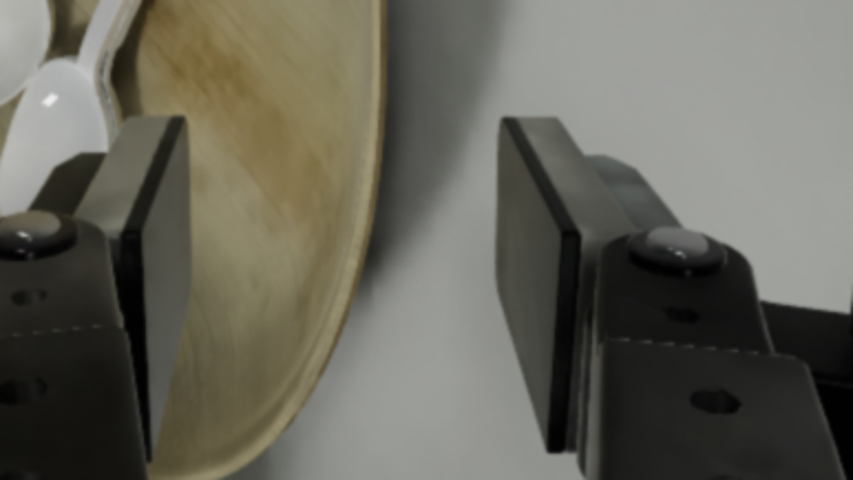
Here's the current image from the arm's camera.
Measured left/right from the fingertips, the white plastic spoon @ (16, 21) sits 0.085 m to the left.
The left/right displacement of the surface at (754, 164) relative to the tool tip is 0.057 m to the right.
The gripper's remaining advance to be level with the white plastic spoon @ (16, 21) is 0.191 m.
